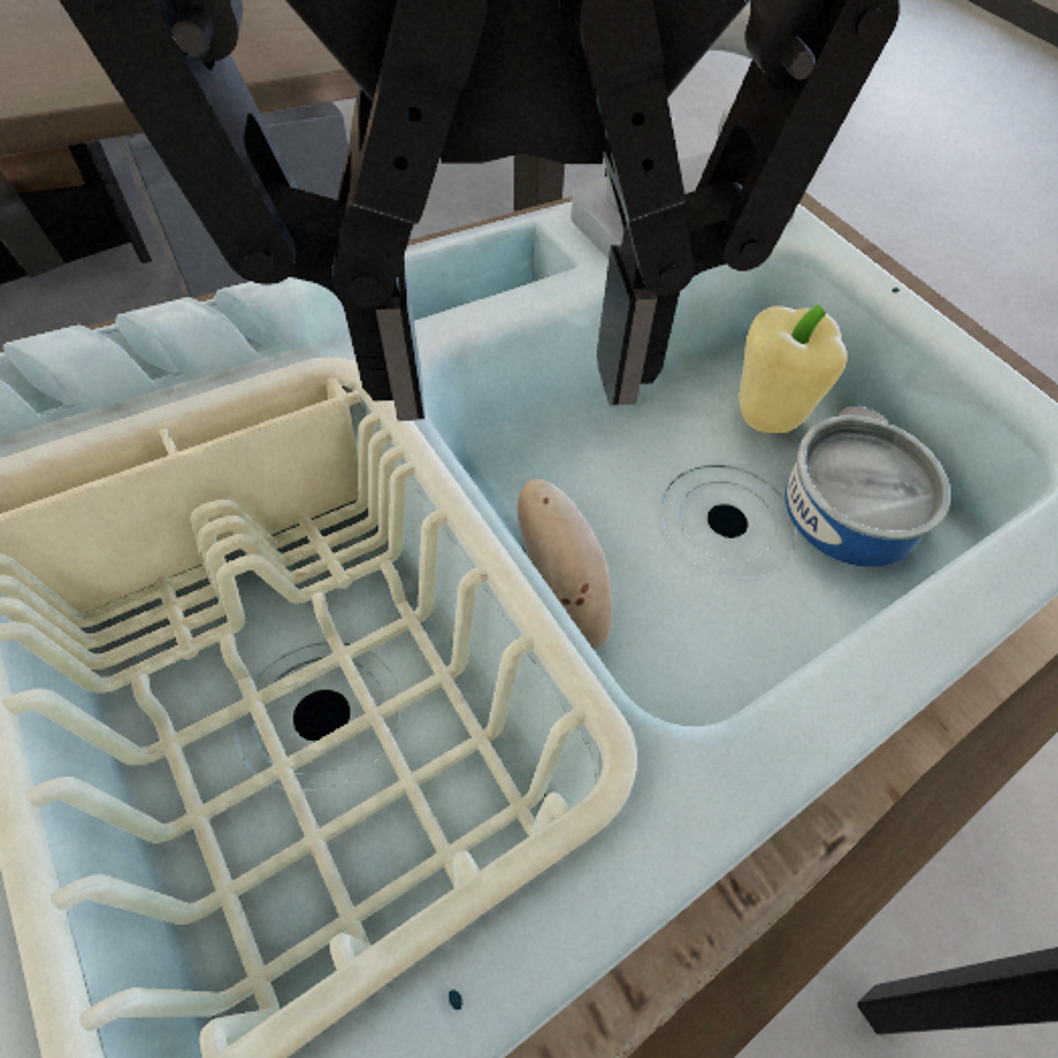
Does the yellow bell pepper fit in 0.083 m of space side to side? yes
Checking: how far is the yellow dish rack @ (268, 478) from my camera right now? Close to 0.248 m.
